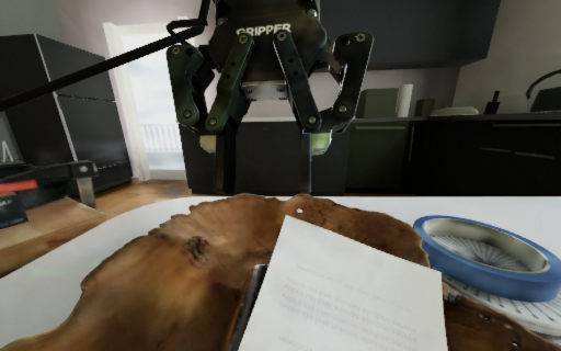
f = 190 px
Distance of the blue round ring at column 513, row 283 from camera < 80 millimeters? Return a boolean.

False

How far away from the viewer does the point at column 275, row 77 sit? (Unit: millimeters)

122 millimeters

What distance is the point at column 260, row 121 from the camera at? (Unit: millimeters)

1994 millimeters

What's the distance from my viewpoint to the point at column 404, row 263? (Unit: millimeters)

89 millimeters

